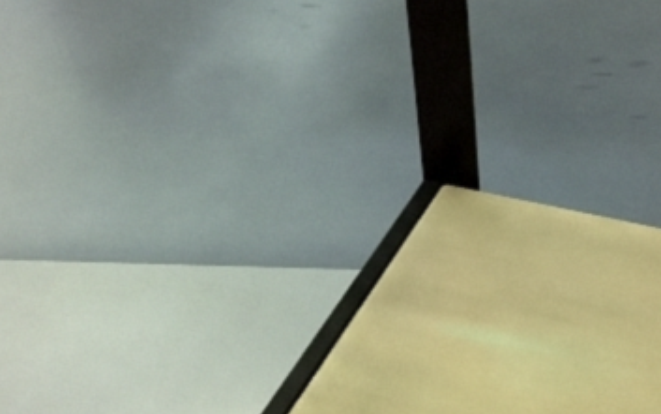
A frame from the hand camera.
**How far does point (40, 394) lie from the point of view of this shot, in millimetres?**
approximately 1688 millimetres

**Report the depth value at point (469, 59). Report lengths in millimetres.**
approximately 227 millimetres

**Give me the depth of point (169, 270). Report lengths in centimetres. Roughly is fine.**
approximately 186 centimetres

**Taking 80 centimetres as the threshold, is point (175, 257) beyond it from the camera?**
yep

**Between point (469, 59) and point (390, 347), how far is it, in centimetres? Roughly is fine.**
approximately 5 centimetres

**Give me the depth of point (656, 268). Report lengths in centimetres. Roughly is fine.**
approximately 22 centimetres

